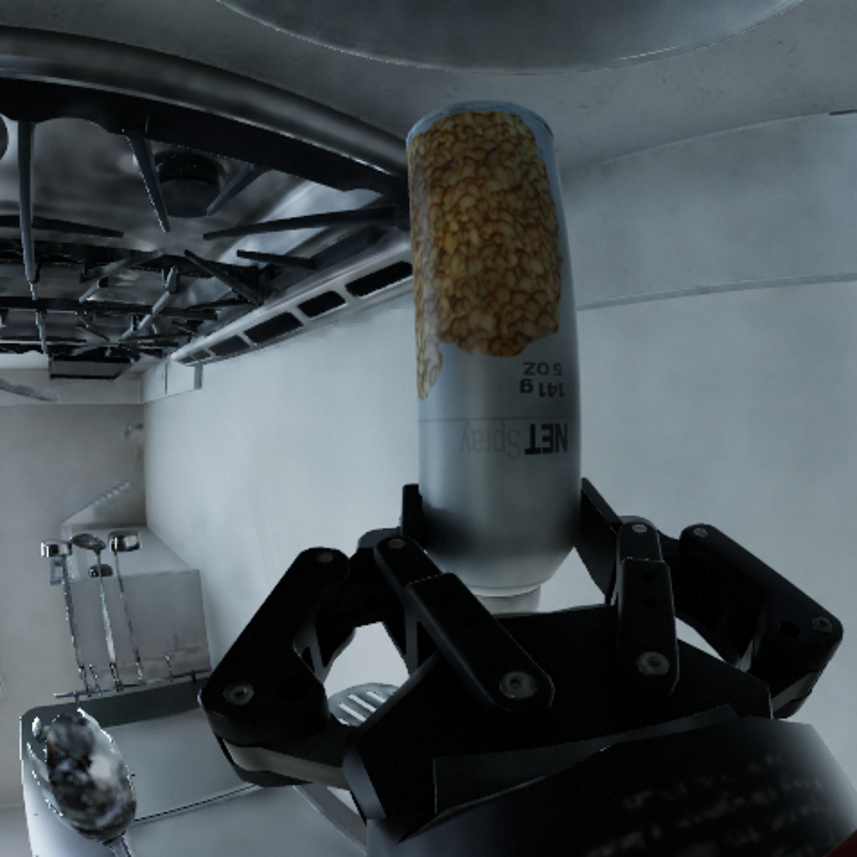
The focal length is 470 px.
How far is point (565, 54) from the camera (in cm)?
11.2
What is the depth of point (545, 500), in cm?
13.1
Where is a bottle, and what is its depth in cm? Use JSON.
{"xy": [462, 230], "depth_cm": 13.1}
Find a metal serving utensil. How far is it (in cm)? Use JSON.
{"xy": [81, 760], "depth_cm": 15.2}
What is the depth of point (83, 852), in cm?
34.0
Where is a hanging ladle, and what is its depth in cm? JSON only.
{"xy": [63, 545], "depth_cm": 68.5}
